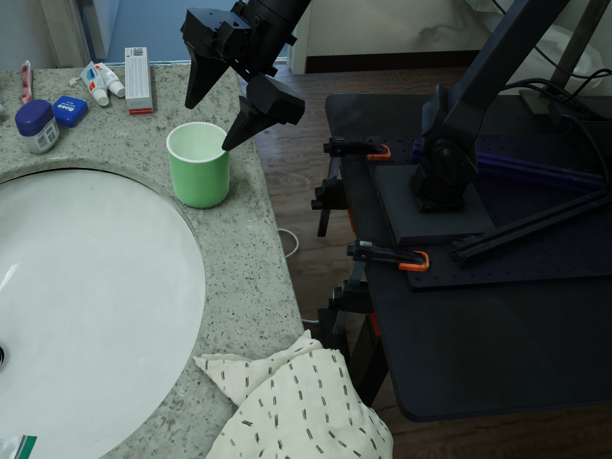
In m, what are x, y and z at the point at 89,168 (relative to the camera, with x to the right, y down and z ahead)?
(-0.309, -0.087, 0.725)

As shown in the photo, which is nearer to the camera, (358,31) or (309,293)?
(309,293)

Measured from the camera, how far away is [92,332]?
672 millimetres

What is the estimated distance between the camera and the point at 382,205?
75.3cm

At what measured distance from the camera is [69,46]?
2065 mm

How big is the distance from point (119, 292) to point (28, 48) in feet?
4.674

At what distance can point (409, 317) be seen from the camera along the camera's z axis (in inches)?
25.14

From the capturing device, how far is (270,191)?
189.4cm

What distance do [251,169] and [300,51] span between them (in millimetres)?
1765

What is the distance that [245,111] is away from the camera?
546mm

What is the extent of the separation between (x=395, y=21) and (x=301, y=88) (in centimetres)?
52.7

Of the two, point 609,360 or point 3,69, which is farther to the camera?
point 3,69

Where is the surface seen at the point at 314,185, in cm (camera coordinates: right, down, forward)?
(3.1, -16.8, 193.8)

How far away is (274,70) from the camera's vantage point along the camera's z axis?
58.4cm

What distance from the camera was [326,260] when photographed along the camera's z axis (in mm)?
1708

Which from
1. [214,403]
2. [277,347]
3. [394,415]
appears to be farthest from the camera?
[394,415]

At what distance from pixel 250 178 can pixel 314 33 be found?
177.2 centimetres
